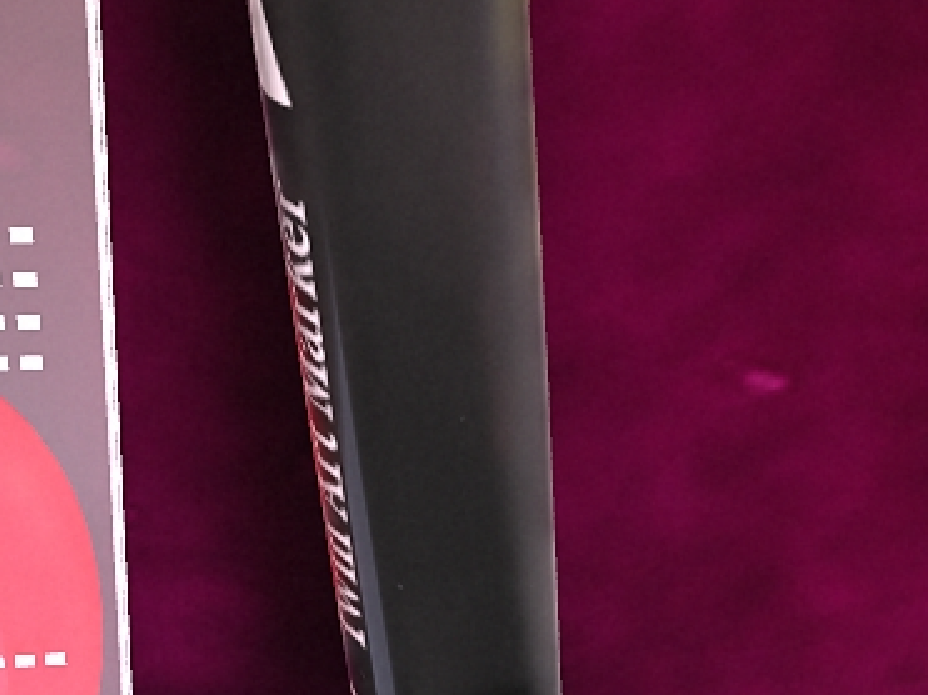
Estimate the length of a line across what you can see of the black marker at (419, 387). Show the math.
Physical size ≈ 1.4 cm
Opposite edges: (305, 394), (547, 381)
Apparent size = √((547 - 305)² + (394 - 381)²) = 242 px
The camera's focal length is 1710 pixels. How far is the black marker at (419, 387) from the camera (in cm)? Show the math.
Depth = focal length × physical size / apparent size = 1710 × 1.4 / 242 = 9.9 cm
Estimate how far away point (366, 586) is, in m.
0.11
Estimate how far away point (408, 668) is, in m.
0.11
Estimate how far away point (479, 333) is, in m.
0.10
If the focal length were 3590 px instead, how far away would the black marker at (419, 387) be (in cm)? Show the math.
Depth = focal length × physical size / apparent size = 3590 × 1.4 / 242 = 20.8 cm
